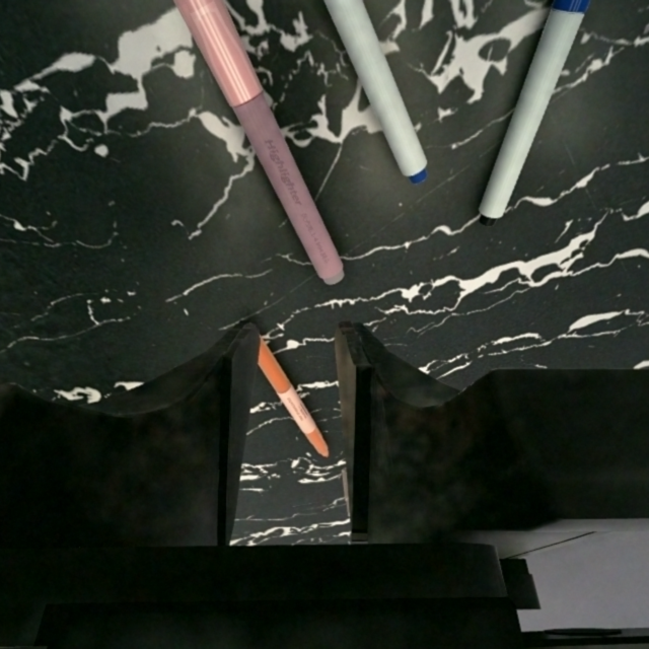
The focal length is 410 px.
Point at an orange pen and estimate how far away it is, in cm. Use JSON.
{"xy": [292, 395], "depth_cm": 24.4}
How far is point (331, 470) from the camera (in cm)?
33.5
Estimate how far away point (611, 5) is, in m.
0.127
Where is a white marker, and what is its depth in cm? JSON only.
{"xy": [543, 90], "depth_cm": 13.3}
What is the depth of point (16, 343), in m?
0.209
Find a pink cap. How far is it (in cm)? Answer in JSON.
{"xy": [244, 86], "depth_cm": 12.5}
